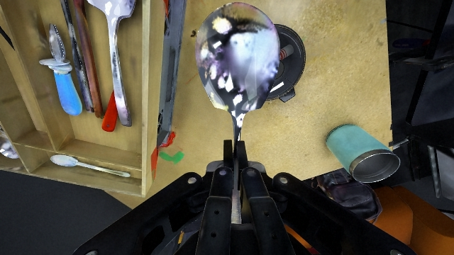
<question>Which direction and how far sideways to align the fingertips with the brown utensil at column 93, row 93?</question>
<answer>left 207 mm</answer>
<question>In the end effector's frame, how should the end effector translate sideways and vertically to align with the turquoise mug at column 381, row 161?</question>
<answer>right 343 mm, down 144 mm</answer>
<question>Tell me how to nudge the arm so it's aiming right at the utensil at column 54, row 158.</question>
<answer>left 350 mm, down 112 mm</answer>
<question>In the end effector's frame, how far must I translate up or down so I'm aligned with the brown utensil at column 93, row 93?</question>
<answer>up 23 mm</answer>
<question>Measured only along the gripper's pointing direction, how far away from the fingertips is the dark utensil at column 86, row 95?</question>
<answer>117 mm</answer>
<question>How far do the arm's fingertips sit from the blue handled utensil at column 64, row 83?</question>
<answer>260 mm</answer>
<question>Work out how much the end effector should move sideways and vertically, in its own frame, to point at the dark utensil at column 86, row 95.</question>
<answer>left 221 mm, up 19 mm</answer>
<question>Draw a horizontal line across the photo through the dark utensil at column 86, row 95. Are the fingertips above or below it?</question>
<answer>below</answer>
